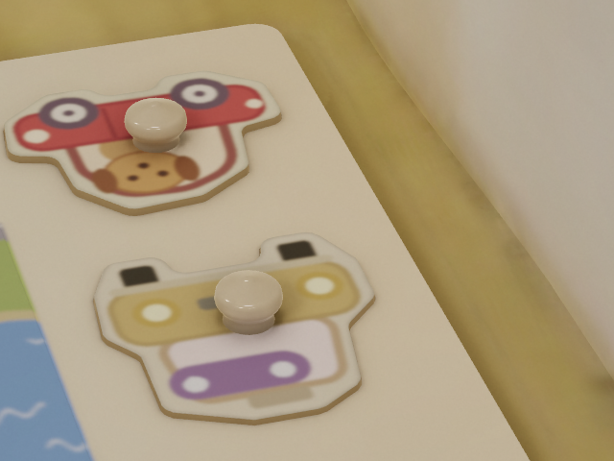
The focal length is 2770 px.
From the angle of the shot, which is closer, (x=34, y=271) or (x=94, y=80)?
(x=34, y=271)

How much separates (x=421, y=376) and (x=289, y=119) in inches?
3.57

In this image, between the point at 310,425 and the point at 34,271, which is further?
the point at 34,271

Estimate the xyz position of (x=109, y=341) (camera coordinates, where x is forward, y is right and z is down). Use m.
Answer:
(0.514, -0.037, 0.021)

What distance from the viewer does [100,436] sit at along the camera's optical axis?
493 millimetres

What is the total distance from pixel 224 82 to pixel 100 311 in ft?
0.275

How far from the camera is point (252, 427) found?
0.495 metres

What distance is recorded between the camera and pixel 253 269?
1.749 feet

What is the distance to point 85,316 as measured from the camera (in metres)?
0.522

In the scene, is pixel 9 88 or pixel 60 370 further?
pixel 9 88

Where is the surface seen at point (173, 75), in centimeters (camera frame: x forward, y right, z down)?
(59.0, -2.8, -3.3)

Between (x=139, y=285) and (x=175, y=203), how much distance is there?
29 mm

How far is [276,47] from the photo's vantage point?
603mm

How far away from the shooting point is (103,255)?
1.766ft

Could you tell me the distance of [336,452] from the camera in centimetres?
49.0

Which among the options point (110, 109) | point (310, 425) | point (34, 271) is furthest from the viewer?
point (110, 109)

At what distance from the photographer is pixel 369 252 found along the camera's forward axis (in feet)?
1.772

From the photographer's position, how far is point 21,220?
54.8 cm

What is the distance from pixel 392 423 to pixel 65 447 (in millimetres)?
59

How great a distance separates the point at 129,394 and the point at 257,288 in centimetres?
3.2

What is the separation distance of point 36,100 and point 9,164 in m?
0.022

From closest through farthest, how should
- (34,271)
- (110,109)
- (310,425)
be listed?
(310,425) < (34,271) < (110,109)

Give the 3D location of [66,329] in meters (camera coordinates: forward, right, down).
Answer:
(0.519, -0.045, 0.019)
